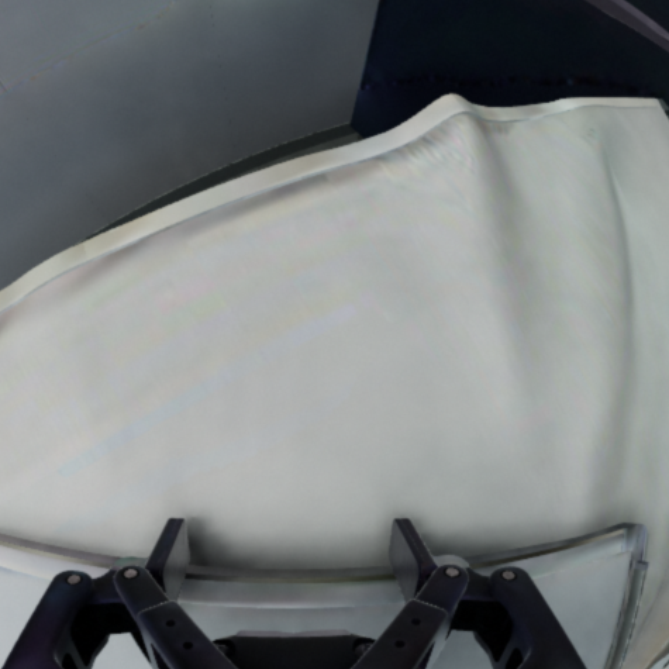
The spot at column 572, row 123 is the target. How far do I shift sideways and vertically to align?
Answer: Right by 0.215 m, up by 0.251 m
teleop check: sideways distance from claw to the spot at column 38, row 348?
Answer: Left by 0.126 m
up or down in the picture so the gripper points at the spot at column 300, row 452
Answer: Up
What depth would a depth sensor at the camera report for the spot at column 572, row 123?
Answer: 0.183 m
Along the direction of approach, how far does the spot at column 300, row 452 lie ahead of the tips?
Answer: 0.006 m
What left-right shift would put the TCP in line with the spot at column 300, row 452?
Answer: Right by 0.004 m
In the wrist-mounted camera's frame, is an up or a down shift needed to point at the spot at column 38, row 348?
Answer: Up
